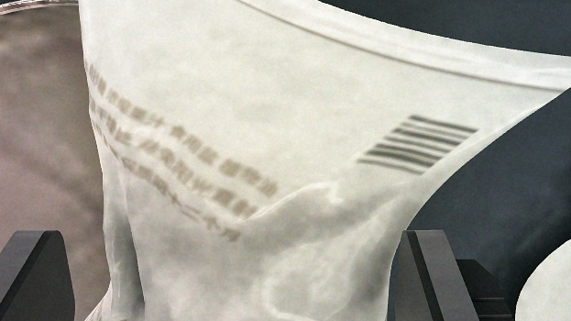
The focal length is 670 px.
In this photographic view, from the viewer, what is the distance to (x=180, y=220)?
120 millimetres

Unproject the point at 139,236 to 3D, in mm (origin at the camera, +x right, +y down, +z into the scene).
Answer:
(-28, 14, 128)

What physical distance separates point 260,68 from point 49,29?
0.224ft

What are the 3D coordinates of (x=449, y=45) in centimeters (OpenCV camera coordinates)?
(3.0, -2.1, 12.4)

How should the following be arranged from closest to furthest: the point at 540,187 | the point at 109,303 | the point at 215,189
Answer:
the point at 215,189 → the point at 109,303 → the point at 540,187

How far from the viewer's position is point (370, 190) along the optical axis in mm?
122

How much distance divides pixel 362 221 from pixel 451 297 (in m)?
0.030

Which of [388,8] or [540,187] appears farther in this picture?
[540,187]

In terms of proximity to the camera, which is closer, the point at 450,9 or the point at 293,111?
the point at 293,111

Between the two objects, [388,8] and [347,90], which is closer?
[347,90]

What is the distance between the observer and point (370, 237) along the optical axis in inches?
4.97

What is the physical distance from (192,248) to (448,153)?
51mm

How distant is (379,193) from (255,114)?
27 mm

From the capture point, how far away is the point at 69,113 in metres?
0.180

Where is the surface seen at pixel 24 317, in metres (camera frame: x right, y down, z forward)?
(-0.040, 0.024, 0.103)

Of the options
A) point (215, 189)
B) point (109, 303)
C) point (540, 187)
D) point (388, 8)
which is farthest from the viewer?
point (540, 187)

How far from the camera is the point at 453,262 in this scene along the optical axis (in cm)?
10.7

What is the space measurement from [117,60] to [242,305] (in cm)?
5.2

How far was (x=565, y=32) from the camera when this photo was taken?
17.0cm

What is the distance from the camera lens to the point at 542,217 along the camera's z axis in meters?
0.195

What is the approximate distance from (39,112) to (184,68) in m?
0.072

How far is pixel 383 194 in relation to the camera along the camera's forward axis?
0.124 m

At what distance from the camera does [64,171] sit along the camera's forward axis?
0.616 ft
